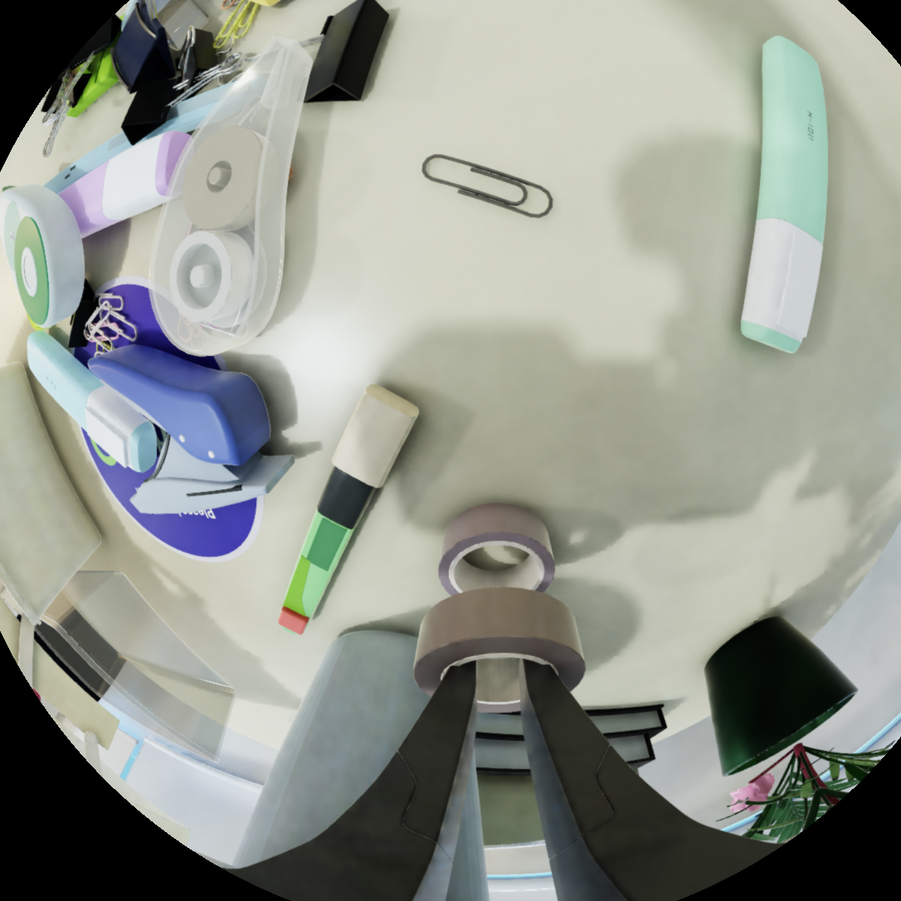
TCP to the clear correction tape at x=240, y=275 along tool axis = 17 millimeters.
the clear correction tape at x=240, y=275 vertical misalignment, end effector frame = 93 millimeters up.
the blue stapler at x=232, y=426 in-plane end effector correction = 72 millimeters left, then 55 millimeters up.
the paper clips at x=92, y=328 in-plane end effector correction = 168 millimeters left, then 89 millimeters up.
